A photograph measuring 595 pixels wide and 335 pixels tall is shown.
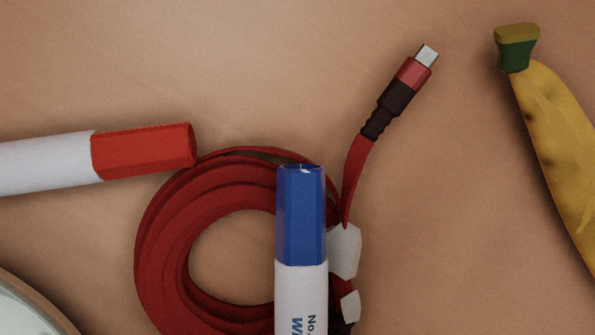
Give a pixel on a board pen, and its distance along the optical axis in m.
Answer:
[302, 304], 0.172 m

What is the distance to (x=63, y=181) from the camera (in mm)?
176

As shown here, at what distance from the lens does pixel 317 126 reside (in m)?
0.191

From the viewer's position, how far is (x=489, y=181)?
19.7 cm

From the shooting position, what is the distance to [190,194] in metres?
0.184

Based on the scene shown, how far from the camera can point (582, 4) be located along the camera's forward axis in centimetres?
18.4

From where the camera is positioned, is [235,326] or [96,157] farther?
[235,326]

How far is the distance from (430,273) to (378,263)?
0.067 feet

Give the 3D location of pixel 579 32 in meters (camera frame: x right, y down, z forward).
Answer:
(0.099, -0.047, 0.186)

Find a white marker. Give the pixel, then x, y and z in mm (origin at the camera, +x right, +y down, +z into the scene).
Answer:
(62, 168), at (-77, 0, 173)

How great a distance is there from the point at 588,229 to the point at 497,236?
0.031 meters

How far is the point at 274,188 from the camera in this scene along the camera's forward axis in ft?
0.610

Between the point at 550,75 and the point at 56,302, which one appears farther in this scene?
the point at 56,302

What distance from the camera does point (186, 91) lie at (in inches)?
7.37

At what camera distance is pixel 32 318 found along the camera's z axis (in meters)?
0.198

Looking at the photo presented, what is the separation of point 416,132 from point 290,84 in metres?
0.048

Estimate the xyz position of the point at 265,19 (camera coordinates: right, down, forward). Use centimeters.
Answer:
(-1.1, -5.1, 18.3)

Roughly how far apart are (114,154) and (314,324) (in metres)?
0.086
